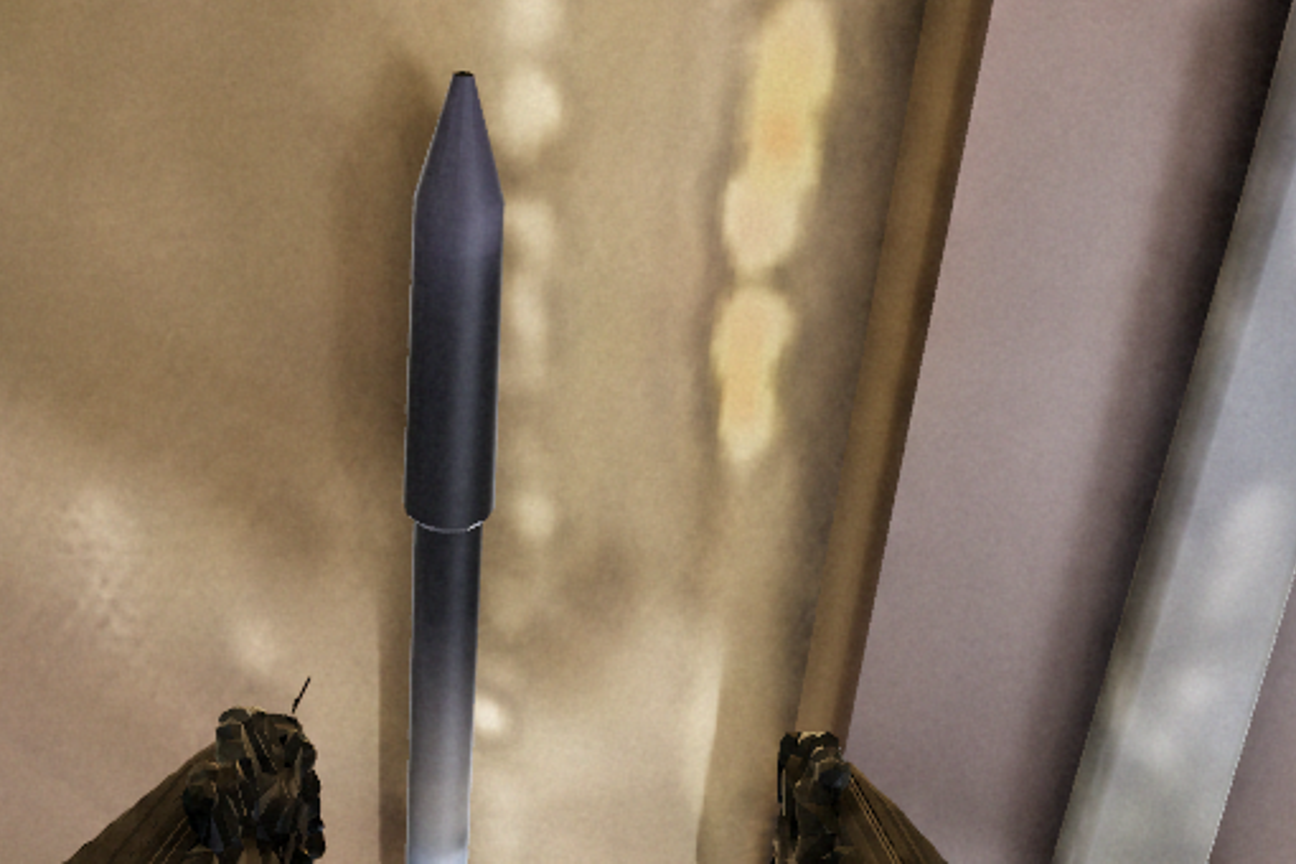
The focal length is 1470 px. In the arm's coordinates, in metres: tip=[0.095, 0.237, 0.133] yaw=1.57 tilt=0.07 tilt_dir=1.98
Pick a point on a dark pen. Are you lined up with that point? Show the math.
Dark pen: at (448, 489)
Going straight down, the gripper lands at: (527, 360)
Error right in the picture ≈ -0.008 m
Error up in the picture ≈ -0.010 m
Picture right, in the arm's axes = (cos(yaw), sin(yaw)) = (cos(1.57), sin(1.57)) = (0.001, 1.000)
Picture up, in the arm's axes = (-sin(yaw), cos(yaw)) = (-1.000, 0.001)
Move = error right · picture right + error up · picture up = -0.008 · (0.001, 1.000) + (-0.010) · (-1.000, 0.001) = (0.010, -0.008) m
New position = tip + move = (0.095, 0.237) + (0.010, -0.008) = (0.105, 0.229) m
Distance to move = √(0.010² + (-0.008)²) = 0.013 m
Lined up (within 0.02 m)? 0.013 < 0.02, so yes
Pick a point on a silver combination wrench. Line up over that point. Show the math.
Silver combination wrench: at (1266, 486)
Going straight down, the gripper lands at: (527, 360)
Error right in the picture ≈ 0.070 m
Error up in the picture ≈ 0.000 m
Picture right, in the arm's axes = (cos(yaw), sin(yaw)) = (cos(1.57), sin(1.57)) = (0.001, 1.000)
Picture up, in the arm's axes = (-sin(yaw), cos(yaw)) = (-1.000, 0.001)
Move = error right · picture right + error up · picture up = 0.070 · (0.001, 1.000) + 0.000 · (-1.000, 0.001) = (0.000, 0.070) m
New position = tip + move = (0.095, 0.237) + (0.000, 0.070) = (0.095, 0.307) m
Distance to move = √(0.000² + 0.070²) = 0.070 m
Already lined up (within 0.02 m)? 0.070 ≥ 0.02, so no
